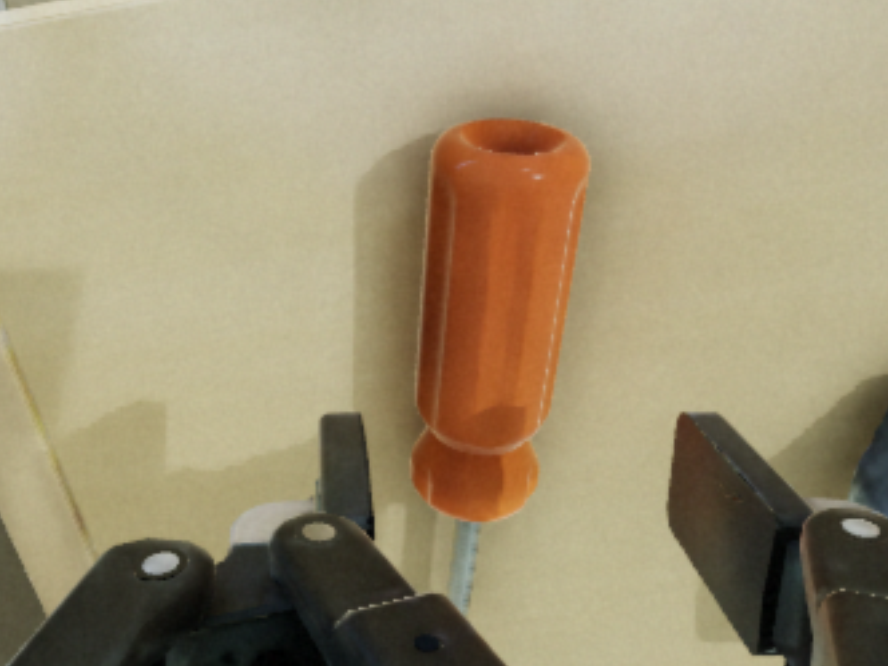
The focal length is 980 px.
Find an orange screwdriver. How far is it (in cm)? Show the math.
Location: (472, 458)
Edges: (452, 518), (517, 118)
Span in the image = √((517 - 452)² + (518 - 118)²) = 405 px
Real span ≈ 8.7 cm
Distance from the camera = focal length × real span / span in the image = 980 × 8.7 / 405 = 21.1 cm
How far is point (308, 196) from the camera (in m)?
0.209
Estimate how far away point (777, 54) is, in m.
0.194
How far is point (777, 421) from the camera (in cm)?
23.8
